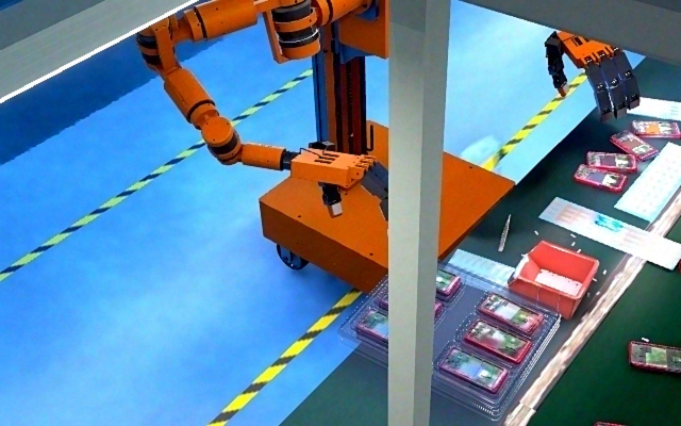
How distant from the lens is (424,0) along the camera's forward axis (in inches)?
29.02

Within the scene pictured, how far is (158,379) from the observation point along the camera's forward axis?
2.613 metres

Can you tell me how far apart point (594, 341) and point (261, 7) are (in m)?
1.032

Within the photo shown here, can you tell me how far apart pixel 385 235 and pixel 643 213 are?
2.650 feet

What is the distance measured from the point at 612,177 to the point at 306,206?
0.978 m

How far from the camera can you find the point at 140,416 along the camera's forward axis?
8.229ft

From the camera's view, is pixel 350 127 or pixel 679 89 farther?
pixel 350 127

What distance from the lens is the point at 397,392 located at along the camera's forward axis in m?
1.101

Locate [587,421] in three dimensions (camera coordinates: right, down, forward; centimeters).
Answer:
(46.6, 39.2, 161.2)

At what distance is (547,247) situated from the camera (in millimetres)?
1870

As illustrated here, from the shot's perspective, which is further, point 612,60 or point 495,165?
point 495,165

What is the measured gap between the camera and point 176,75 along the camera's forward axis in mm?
1887

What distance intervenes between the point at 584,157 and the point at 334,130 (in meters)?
0.796

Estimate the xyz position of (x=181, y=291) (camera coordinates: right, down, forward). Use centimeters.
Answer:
(-54.0, 26.6, 290.4)

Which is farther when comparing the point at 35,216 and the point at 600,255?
the point at 35,216

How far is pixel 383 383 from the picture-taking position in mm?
1690

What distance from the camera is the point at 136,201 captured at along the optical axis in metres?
3.287
